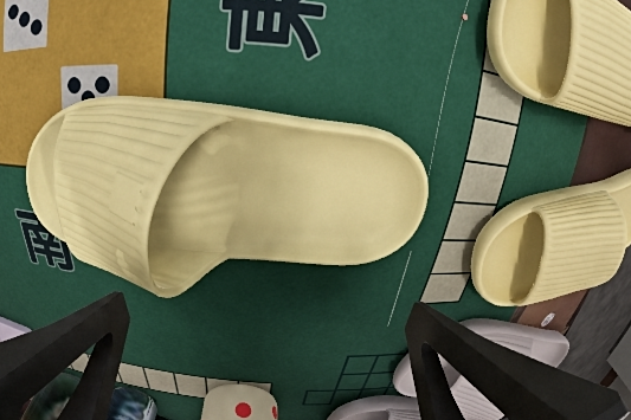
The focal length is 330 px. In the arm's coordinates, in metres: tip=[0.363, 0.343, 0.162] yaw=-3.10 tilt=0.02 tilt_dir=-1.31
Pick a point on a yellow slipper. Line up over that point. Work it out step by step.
Yellow slipper: at (573, 233)
Spot straight below the gripper: (271, 200)
Offset right in the picture ≈ 0.211 m
Offset up in the picture ≈ -0.005 m
Picture right, in the arm's axes = (cos(yaw), sin(yaw)) = (cos(-3.10), sin(-3.10)) = (-0.999, -0.042)
Picture up, in the arm's axes = (-sin(yaw), cos(yaw)) = (0.042, -0.999)
Move = offset right × picture right + offset up × picture up = 0.211 × (-0.999, -0.042) + (-0.005) × (0.042, -0.999) = (-0.211, -0.004) m
New position = tip + move = (0.363, 0.343) + (-0.211, -0.004) = (0.152, 0.339) m
Distance to move = √((-0.211)² + (-0.004)²) = 0.211 m
Lined up before moving (within 0.02 m)? 0.211 ≥ 0.02, so no
